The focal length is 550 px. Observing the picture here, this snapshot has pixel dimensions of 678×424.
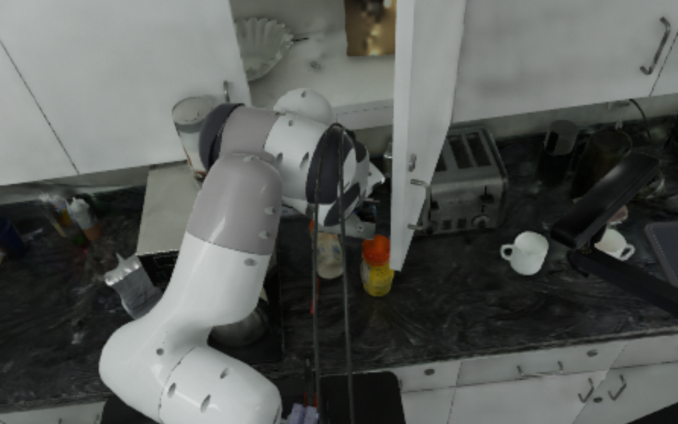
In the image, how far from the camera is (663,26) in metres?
1.057

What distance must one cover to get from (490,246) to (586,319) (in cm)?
29.2

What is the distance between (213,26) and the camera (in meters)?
0.933

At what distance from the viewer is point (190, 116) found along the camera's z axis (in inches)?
38.12

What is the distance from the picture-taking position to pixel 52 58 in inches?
36.82

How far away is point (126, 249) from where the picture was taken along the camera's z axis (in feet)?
5.201

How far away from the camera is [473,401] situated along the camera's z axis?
61.42 inches

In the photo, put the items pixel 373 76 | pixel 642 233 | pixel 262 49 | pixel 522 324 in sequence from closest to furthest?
1. pixel 373 76
2. pixel 262 49
3. pixel 522 324
4. pixel 642 233

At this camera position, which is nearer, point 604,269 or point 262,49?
point 604,269

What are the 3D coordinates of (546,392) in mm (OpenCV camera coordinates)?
(573, 504, 1562)

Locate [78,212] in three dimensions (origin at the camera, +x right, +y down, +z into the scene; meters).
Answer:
(-0.755, 0.000, 1.529)

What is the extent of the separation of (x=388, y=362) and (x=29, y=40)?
3.299 ft

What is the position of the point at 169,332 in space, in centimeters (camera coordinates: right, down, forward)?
(-20.3, 14.3, 63.6)

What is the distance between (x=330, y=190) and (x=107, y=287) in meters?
1.056

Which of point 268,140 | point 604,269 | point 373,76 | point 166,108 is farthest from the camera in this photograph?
point 373,76

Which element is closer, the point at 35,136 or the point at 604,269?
the point at 604,269

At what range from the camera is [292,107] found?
784 mm

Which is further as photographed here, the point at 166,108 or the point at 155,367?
the point at 166,108

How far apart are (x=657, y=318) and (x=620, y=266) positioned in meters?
0.730

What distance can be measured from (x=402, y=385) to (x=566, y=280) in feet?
1.616

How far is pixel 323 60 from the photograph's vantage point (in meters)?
1.235

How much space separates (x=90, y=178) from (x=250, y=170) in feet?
3.752

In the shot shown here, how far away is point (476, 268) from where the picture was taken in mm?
1471
